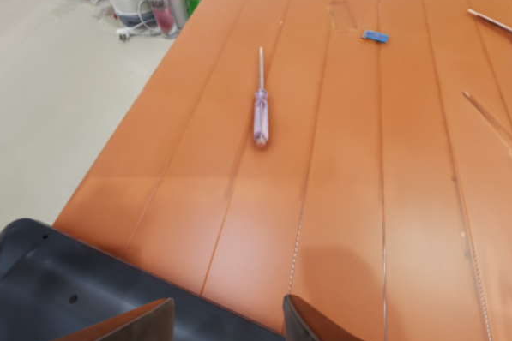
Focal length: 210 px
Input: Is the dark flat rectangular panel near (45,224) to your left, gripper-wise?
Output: yes
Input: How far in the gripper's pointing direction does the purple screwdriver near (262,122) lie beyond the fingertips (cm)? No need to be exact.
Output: 11
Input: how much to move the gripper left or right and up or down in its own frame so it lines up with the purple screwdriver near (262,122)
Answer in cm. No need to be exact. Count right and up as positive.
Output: (2, 8)
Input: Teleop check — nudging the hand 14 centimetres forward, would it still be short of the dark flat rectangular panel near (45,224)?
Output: no
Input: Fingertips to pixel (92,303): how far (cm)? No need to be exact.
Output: 10
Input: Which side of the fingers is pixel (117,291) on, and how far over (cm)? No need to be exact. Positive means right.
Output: -7
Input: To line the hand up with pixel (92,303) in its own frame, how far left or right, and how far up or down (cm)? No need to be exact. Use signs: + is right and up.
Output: (-8, -3)
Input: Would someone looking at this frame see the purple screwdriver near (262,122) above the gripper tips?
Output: yes
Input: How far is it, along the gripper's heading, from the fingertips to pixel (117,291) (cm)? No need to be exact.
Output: 5
